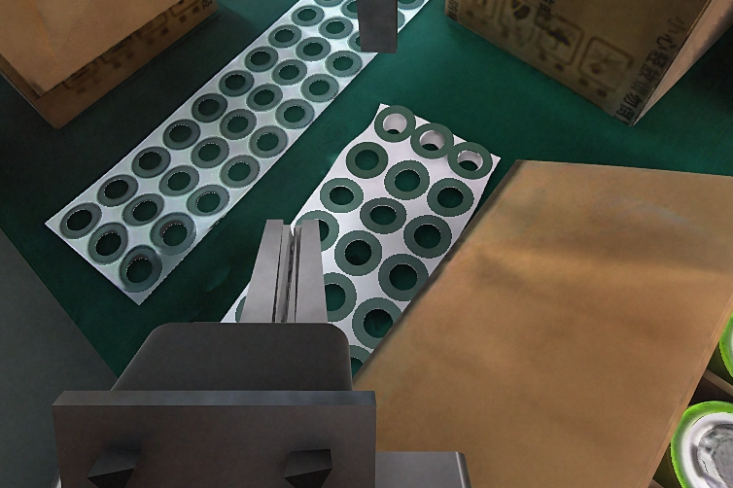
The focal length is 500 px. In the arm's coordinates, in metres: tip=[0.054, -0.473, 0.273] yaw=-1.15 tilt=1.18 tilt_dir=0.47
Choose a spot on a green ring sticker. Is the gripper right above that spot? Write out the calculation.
Green ring sticker: pixel (430, 156)
Spot straight below the gripper: (347, 376)
Error right in the image ~ 0.065 m
Error up in the image ~ 0.150 m
Image right, in the arm's axes = (cos(yaw), sin(yaw)) = (cos(-1.15), sin(-1.15)) = (0.408, -0.913)
Image up, in the arm's axes = (-sin(yaw), cos(yaw)) = (0.913, 0.408)
Move = error right * image right + error up * image up = 0.065 * (0.408, -0.913) + 0.150 * (0.913, 0.408) = (0.163, 0.002) m
New position = tip + move = (0.054, -0.473) + (0.163, 0.002) = (0.217, -0.471) m
Length of the move = sqrt(0.163**2 + 0.002**2) = 0.163 m
Lined up (within 0.02 m)? 0.163 >= 0.02, so no
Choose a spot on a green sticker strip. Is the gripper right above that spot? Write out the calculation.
Green sticker strip: pixel (212, 179)
Spot straight below the gripper: (347, 376)
Error right in the image ~ -0.102 m
Error up in the image ~ 0.145 m
Image right, in the arm's axes = (cos(yaw), sin(yaw)) = (cos(-1.15), sin(-1.15)) = (0.408, -0.913)
Image up, in the arm's axes = (-sin(yaw), cos(yaw)) = (0.913, 0.408)
Move = error right * image right + error up * image up = -0.102 * (0.408, -0.913) + 0.145 * (0.913, 0.408) = (0.091, 0.152) m
New position = tip + move = (0.054, -0.473) + (0.091, 0.152) = (0.145, -0.321) m
Length of the move = sqrt(0.091**2 + 0.152**2) = 0.177 m
Lined up (within 0.02 m)? 0.177 >= 0.02, so no
